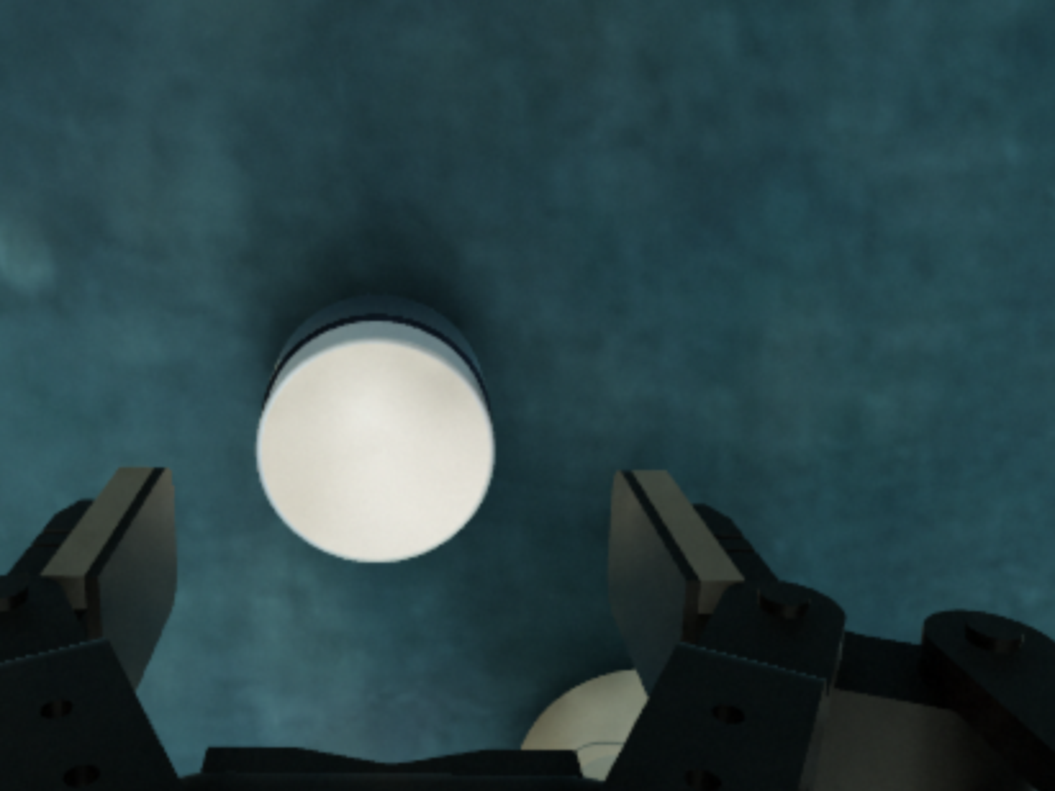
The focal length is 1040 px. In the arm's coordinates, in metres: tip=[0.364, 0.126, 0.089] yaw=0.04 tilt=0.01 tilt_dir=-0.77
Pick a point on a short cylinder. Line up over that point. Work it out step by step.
Short cylinder: pixel (327, 319)
Going straight down, the gripper lands at: (392, 475)
Gap right in the picture ≈ -0.012 m
Gap up in the picture ≈ 0.024 m
Picture right, in the arm's axes = (cos(yaw), sin(yaw)) = (cos(0.04), sin(0.04)) = (0.999, 0.040)
Picture up, in the arm's axes = (-sin(yaw), cos(yaw)) = (-0.040, 0.999)
Move = gap right × picture right + gap up × picture up = -0.012 × (0.999, 0.040) + 0.024 × (-0.040, 0.999) = (-0.013, 0.023) m
Target = tip + move = (0.364, 0.126) + (-0.013, 0.023) = (0.351, 0.149) m
Length of the move = √((-0.013)² + 0.023²) = 0.026 m
Lined up to begin with (within 0.02 m)? 0.026 ≥ 0.02, so no
